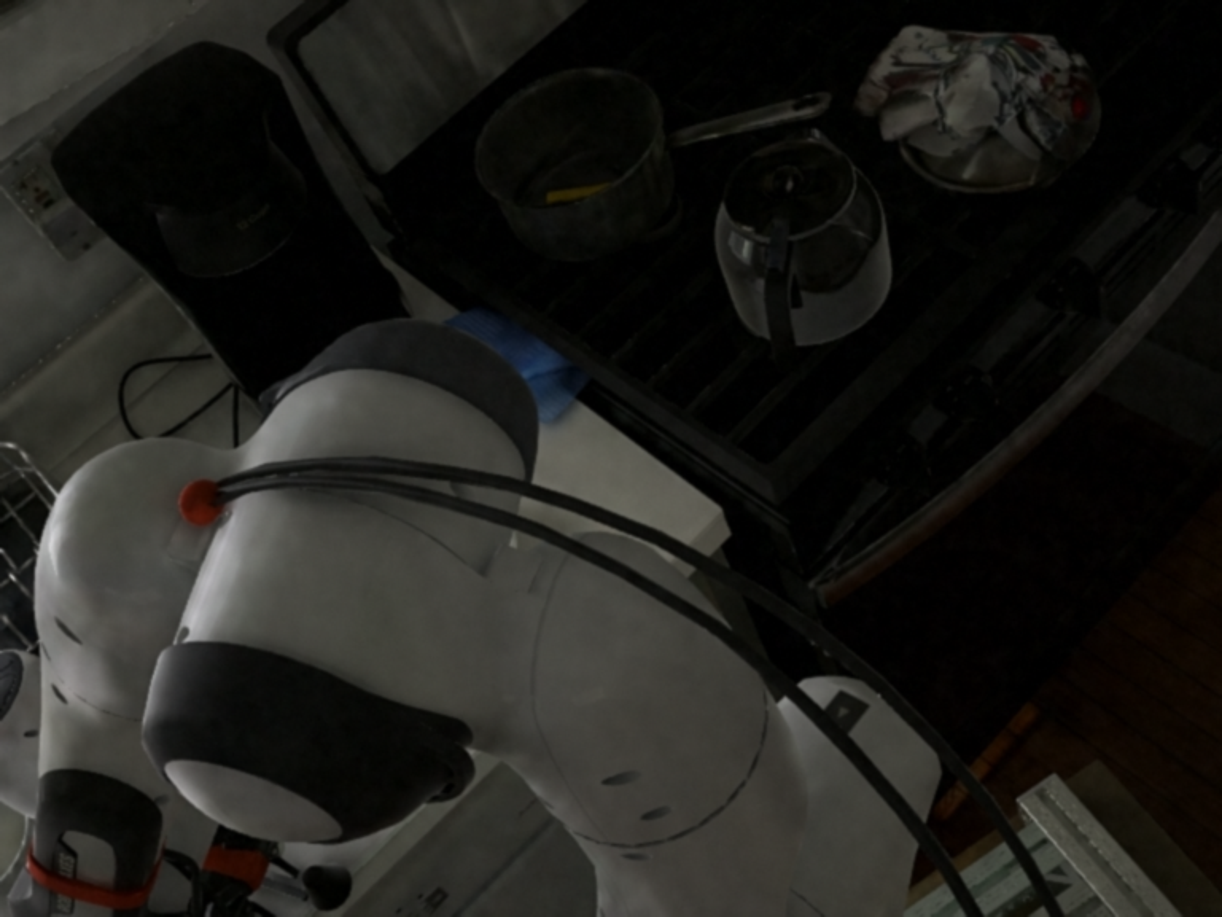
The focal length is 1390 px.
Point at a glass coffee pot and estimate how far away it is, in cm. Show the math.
Pixel: (794, 271)
Opposite edges: (743, 160), (859, 327)
Size in pixels = sqrt((859 - 743)^2 + (327 - 160)^2) = 203 px
Physical size ≈ 17.7 cm
Distance = focal length * physical size / size in pixels = 1390 * 17.7 / 203 = 121.2 cm
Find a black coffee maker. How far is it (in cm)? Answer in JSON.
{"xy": [190, 210], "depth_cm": 114.6}
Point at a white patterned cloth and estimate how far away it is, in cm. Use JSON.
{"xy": [1049, 83], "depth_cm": 116.4}
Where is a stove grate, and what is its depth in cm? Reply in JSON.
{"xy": [869, 395], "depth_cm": 119.1}
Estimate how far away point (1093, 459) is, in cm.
162.4
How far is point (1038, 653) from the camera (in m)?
1.85
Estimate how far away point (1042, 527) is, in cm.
162.3
